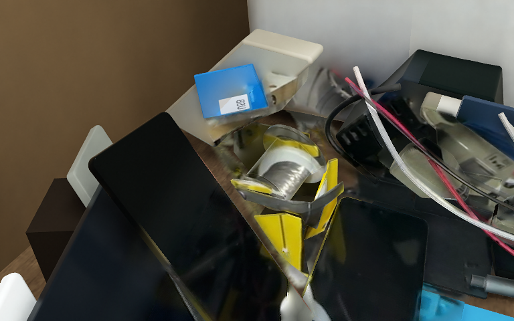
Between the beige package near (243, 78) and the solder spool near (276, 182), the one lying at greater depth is the beige package.
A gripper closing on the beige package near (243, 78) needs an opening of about 6.4 centimetres.
